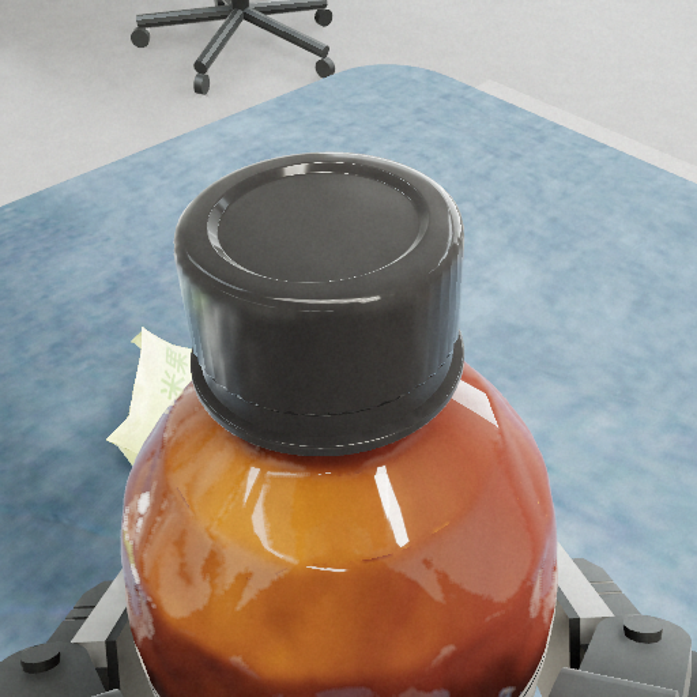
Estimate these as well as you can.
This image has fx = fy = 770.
1. Range to the spot at (193, 556)?
Approx. 3.6 inches.
2. What is the distance between the camera and the spot at (155, 236)?
Approx. 20.0 inches.
3. What is the depth value of the spot at (189, 689)?
Approx. 3.8 inches.
4. What's the length of the vector from the spot at (189, 689) to the spot at (193, 556)?
Approx. 0.8 inches.
